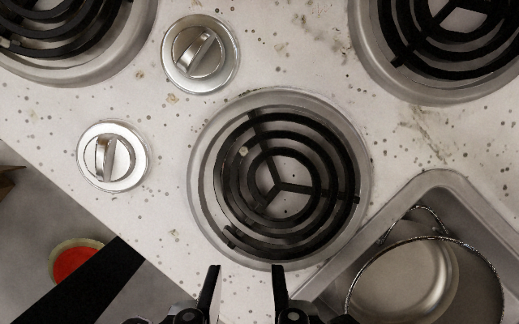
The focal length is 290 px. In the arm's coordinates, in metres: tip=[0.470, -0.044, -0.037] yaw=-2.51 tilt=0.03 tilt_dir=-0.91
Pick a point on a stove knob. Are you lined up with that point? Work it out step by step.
Stove knob: at (189, 54)
Going straight down, the gripper lands at: (249, 247)
Offset right in the image: about -0.037 m
Offset up in the image: about 0.130 m
Image right, in the arm's axes = (cos(yaw), sin(yaw)) = (cos(-2.51), sin(-2.51)) = (-0.807, -0.590)
Image up, in the arm's axes = (-sin(yaw), cos(yaw)) = (0.590, -0.807)
Move = offset right * image right + offset up * image up = -0.037 * (-0.807, -0.590) + 0.130 * (0.590, -0.807) = (0.107, -0.083) m
Goal = tip + move = (0.470, -0.044) + (0.107, -0.083) = (0.577, -0.127) m
Length of the move = sqrt(0.107^2 + (-0.083)^2) = 0.135 m
Lined up (within 0.02 m)? 0.135 >= 0.02, so no
